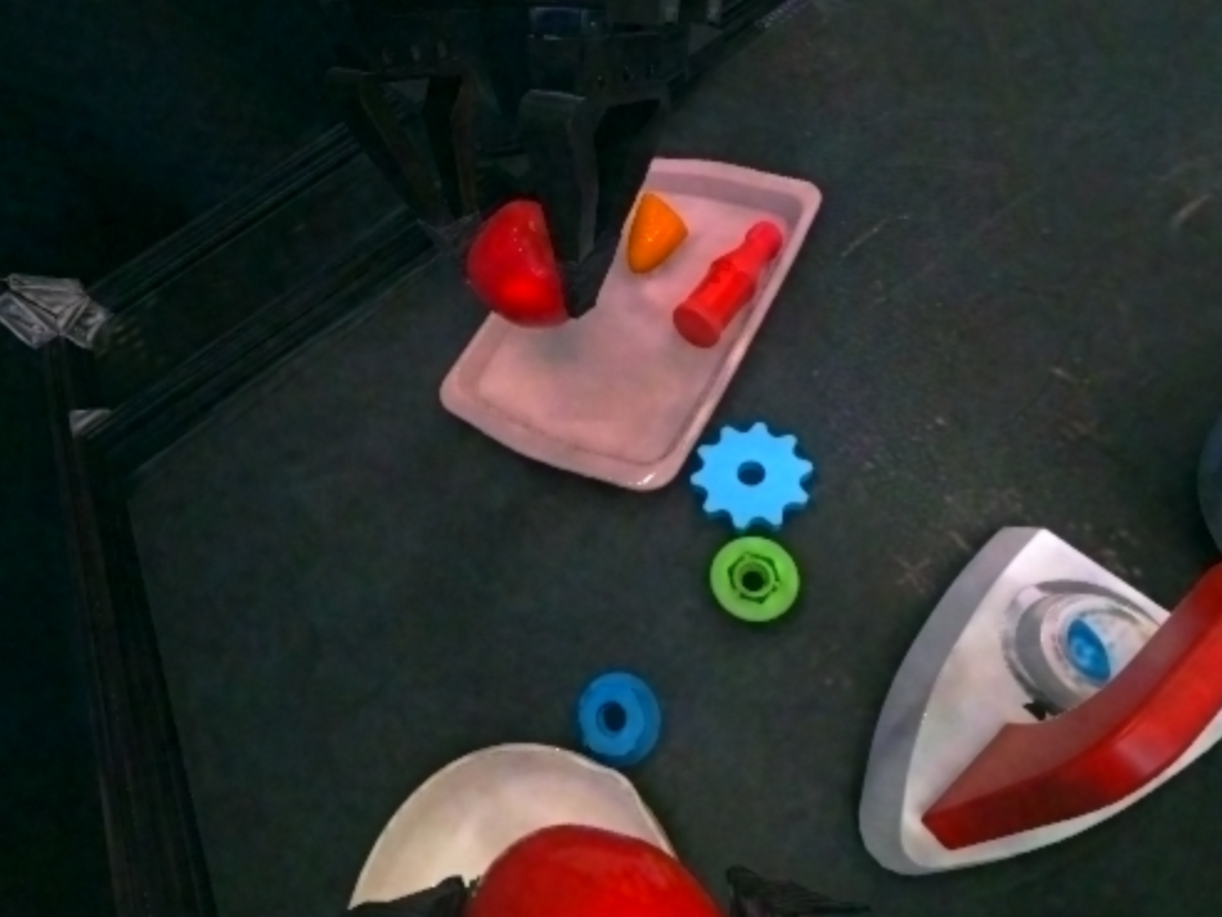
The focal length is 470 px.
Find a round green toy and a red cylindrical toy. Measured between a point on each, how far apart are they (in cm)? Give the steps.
Round green toy: pixel (728, 565), depth: about 19.7 cm
Red cylindrical toy: pixel (721, 277), depth: about 24.1 cm
Difference across the image: about 14.0 cm
Depth difference = 24.1 - 19.7 = 4.4 cm
Distance = sqrt(difference across the image^2 + depth difference^2) = sqrt(14.0^2 + 4.4^2) = 14.7 cm
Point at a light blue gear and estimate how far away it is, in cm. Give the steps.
Pixel: (766, 505)
Opposite edges: (690, 482), (811, 473)
Size in pixels = sqrt((811 - 690)^2 + (482 - 473)^2) = 121 px
Physical size: about 5.3 cm
Depth = focal length * physical size / size in pixels = 470 * 5.3 / 121 = 20.6 cm
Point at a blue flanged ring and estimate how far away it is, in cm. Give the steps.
Pixel: (622, 749)
Opposite edges: (576, 720), (660, 720)
Size in pixels = 660 - 576 = 84 px
Physical size: about 3.3 cm
Depth = focal length * physical size / size in pixels = 470 * 3.3 / 84 = 18.5 cm
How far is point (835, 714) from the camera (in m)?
0.180
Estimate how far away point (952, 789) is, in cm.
14.1
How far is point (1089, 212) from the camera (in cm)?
24.6
